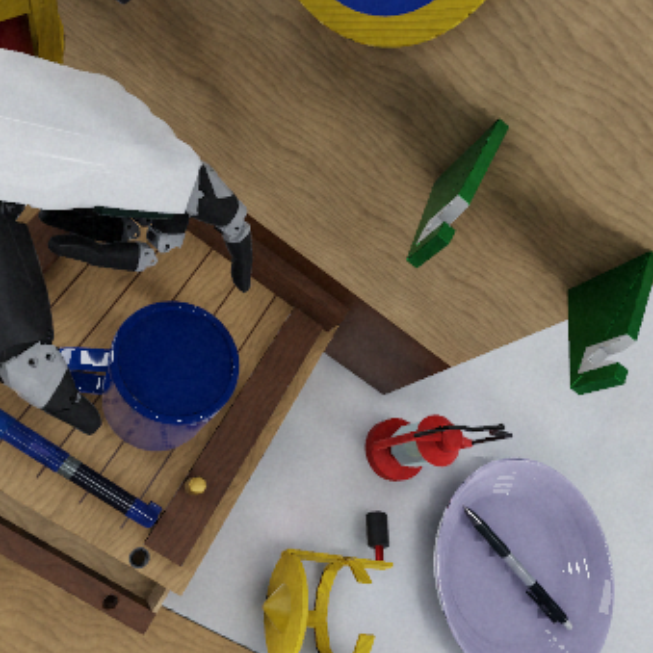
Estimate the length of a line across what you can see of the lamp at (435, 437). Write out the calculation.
Physical size ≈ 4.0 cm
Opposite edges: (428, 416), (445, 465)
Size in the image = √((445 − 428)² + (465 − 416)²) = 52 px
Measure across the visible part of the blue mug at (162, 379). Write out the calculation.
Physical size ≈ 7.6 cm
Opposite edges: (130, 316), (192, 436)
Size in the image = √((192 − 130)² + (436 − 316)²) = 135 px
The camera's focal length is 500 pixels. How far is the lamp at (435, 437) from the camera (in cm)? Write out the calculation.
Distance = focal length × physical size / size in the image = 500 × 4.0 / 52 = 38.5 cm
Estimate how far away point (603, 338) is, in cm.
22.0
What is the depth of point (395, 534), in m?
0.44
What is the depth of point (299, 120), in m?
0.26
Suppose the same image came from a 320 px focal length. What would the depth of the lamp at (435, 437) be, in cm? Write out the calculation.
Distance = focal length × physical size / size in the image = 320 × 4.0 / 52 = 24.6 cm
